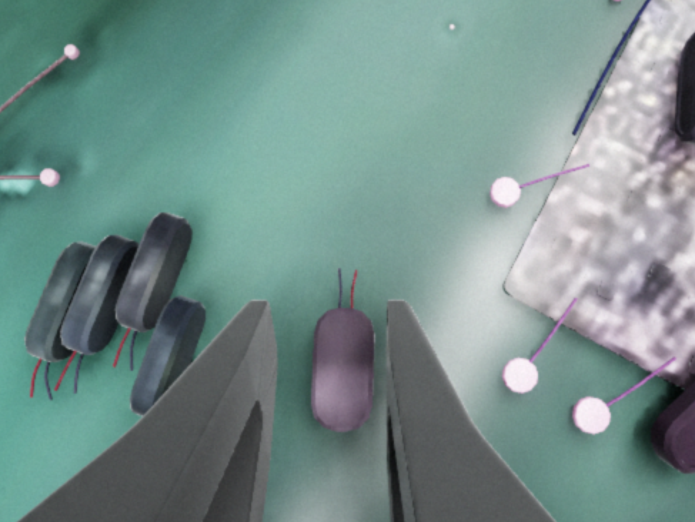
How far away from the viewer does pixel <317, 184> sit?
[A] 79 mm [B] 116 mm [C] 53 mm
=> [B] 116 mm
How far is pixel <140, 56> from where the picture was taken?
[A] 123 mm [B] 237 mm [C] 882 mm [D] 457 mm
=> [A] 123 mm
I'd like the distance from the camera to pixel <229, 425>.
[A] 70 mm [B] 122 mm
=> [A] 70 mm
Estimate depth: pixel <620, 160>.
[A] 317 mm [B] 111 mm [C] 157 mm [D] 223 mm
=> [B] 111 mm
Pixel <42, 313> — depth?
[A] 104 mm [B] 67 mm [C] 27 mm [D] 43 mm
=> [A] 104 mm
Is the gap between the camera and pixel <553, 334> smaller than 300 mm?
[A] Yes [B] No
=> [A] Yes
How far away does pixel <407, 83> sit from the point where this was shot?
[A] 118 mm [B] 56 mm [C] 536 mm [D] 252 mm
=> [A] 118 mm
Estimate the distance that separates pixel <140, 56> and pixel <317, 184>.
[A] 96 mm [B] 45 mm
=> [B] 45 mm
